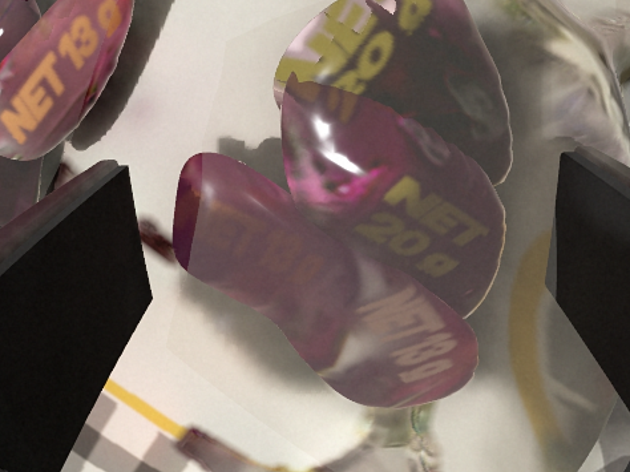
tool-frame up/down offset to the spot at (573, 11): 1.6 inches up.
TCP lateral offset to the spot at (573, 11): 2.4 inches to the right.
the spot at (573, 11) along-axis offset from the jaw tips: 1.7 inches.
